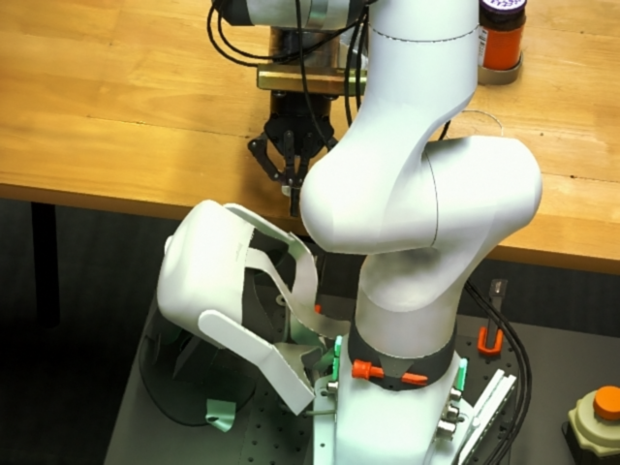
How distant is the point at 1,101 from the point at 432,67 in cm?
91.2

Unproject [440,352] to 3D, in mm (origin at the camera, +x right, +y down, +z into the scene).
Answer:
(143, 131, 2257)

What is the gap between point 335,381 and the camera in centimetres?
234.5

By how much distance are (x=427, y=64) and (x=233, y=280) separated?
397mm

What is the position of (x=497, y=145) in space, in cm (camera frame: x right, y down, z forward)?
(19.4, -9.0, 213.4)

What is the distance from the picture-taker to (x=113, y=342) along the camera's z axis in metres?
3.618

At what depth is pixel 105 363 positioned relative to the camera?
358.2 centimetres

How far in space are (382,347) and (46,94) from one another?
755mm

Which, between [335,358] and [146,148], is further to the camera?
[146,148]

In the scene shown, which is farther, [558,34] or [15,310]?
[15,310]

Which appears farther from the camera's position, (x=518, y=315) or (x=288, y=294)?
(x=518, y=315)

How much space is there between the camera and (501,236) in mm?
2152

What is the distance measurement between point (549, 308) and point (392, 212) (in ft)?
5.551

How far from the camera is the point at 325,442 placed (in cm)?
232.4

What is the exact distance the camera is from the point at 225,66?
2.841 meters

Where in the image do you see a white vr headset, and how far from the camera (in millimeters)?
(212,295), 2273 millimeters

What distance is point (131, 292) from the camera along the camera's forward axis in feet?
12.156

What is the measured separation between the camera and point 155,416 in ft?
7.924
